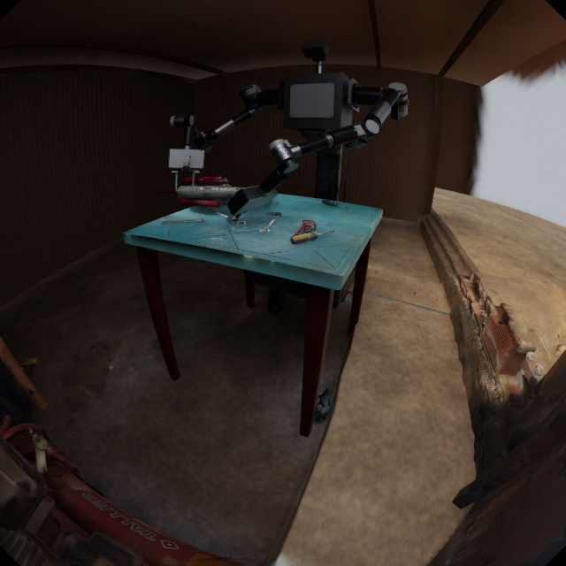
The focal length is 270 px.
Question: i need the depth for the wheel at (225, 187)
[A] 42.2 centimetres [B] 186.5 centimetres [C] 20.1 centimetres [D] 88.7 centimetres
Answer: [D]

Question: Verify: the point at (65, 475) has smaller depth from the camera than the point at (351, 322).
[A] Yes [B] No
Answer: [A]

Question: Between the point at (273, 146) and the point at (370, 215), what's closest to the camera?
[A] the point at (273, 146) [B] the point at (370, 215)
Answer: [A]

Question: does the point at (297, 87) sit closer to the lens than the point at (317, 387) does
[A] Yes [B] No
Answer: [B]

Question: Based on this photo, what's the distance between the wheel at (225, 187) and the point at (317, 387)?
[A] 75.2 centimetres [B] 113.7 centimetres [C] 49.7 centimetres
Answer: [A]

